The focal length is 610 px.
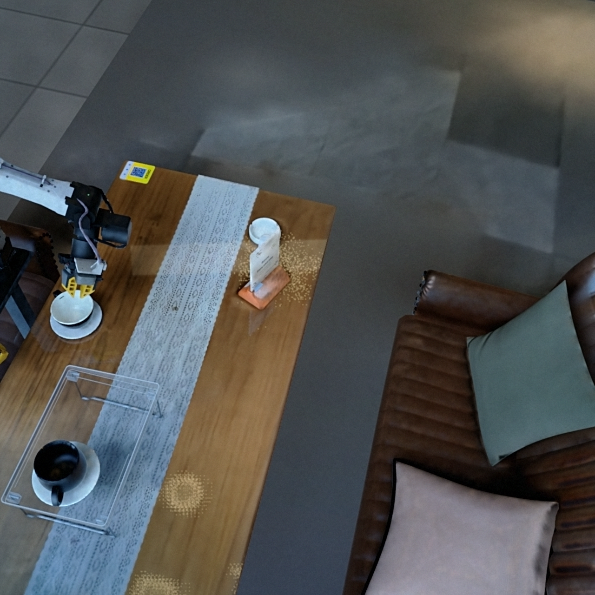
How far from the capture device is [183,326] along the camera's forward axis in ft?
5.311

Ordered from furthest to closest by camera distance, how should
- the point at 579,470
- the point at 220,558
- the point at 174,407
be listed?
the point at 579,470
the point at 174,407
the point at 220,558

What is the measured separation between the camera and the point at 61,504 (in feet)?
3.925

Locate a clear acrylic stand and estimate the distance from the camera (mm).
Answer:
(76, 408), 1321 mm

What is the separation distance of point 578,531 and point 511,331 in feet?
1.894

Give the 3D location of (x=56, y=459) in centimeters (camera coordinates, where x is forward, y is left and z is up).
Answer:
(124.2, 49.4, -33.3)

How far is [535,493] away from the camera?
171.1cm

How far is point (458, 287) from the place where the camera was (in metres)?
2.002

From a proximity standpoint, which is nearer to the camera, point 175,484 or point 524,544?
point 175,484

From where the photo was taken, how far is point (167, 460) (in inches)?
55.76

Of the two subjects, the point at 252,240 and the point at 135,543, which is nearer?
the point at 135,543

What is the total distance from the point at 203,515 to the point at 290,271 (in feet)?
2.334

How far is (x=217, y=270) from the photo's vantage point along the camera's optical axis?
5.669 ft

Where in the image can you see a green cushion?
[533,378]

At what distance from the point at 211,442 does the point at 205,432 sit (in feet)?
0.097

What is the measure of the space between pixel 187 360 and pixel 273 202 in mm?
595

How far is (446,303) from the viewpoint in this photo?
2.018 m

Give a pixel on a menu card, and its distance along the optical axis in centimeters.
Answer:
[267, 258], 160.9 centimeters

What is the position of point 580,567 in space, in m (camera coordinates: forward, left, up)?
(1.451, -0.679, -0.647)

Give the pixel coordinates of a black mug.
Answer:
(52, 472)

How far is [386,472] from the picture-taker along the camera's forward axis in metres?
1.766
